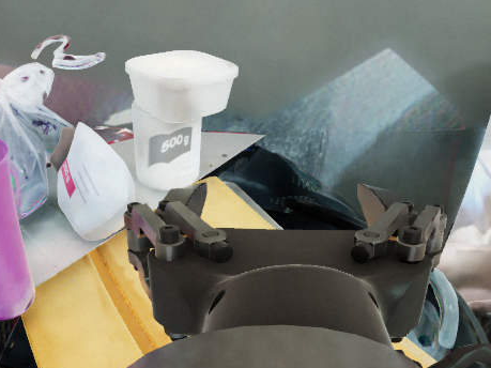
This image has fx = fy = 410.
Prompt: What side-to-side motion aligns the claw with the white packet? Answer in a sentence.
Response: The sideways correction needed to align the end effector with the white packet is 20 centimetres left.

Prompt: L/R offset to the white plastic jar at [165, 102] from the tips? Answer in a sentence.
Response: Compared with the fingertips, the white plastic jar sits off to the side by 13 centimetres left.

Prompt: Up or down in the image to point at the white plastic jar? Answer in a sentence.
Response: From the wrist cam's viewpoint, getting the tool on the white plastic jar means going up.

